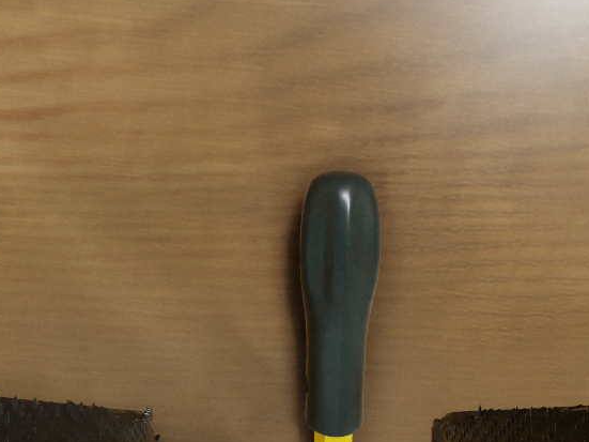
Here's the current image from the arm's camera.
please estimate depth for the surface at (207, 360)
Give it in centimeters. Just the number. 14.2
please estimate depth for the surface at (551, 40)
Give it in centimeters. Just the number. 12.2
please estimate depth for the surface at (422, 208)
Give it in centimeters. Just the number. 13.2
